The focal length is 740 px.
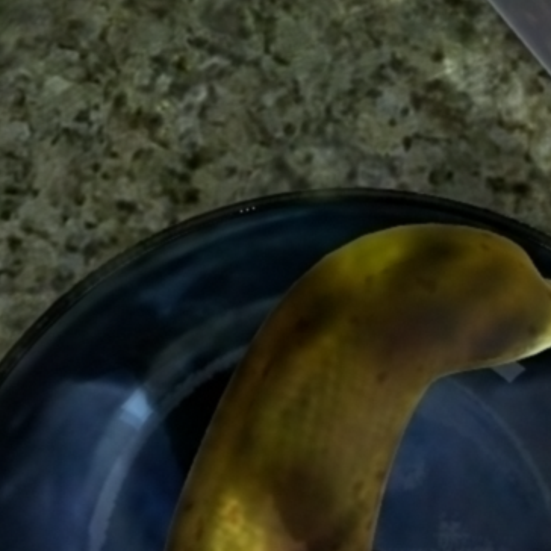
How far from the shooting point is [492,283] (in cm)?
13.7

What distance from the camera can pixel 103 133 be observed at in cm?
24.8

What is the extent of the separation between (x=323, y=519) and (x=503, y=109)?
0.16 meters

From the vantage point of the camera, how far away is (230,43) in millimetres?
253

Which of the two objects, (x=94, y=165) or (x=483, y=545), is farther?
(x=94, y=165)

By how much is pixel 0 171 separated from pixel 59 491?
0.354ft

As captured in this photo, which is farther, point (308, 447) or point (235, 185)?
point (235, 185)

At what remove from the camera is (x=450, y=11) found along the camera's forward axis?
252 mm

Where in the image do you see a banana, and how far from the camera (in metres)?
(336, 344), 0.135 metres

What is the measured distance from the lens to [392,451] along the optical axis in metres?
0.14

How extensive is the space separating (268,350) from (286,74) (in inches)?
5.29

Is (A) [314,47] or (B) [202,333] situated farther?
(A) [314,47]

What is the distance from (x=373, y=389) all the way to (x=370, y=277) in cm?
2.1

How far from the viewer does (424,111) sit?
245mm

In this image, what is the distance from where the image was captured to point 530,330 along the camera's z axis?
140 mm

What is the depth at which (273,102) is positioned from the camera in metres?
0.25

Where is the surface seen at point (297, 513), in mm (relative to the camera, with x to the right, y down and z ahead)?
(4, 42, 132)

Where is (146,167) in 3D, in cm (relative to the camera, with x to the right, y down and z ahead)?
(-4.2, -3.5, 24.5)
